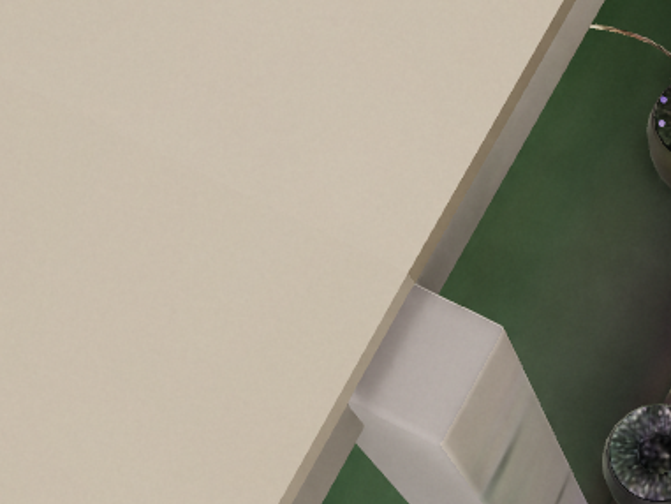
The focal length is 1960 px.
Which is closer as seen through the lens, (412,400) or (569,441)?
(412,400)

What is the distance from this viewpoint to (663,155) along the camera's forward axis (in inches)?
35.89

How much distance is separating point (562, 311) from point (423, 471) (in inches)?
17.14

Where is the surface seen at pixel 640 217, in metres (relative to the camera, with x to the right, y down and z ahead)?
(0.147, -0.017, 0.944)

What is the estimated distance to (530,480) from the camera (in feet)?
1.810

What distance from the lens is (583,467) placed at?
911 millimetres

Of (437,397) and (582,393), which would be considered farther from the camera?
(582,393)

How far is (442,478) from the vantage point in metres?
0.504

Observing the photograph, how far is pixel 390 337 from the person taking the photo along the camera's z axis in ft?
1.526

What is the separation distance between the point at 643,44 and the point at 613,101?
0.109ft

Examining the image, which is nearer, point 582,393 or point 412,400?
point 412,400

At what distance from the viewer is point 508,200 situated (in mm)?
962

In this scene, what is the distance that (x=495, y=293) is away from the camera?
948 mm

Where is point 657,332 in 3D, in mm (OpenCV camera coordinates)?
(152, 38, 924)

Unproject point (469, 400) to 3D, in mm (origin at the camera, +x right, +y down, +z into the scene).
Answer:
(31, 35, 458)

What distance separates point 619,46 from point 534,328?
5.96 inches

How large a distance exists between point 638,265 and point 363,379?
0.494 meters

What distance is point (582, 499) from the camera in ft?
2.066

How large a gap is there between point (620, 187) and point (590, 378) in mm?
96

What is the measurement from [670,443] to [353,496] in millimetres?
160

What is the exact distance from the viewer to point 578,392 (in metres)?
0.923
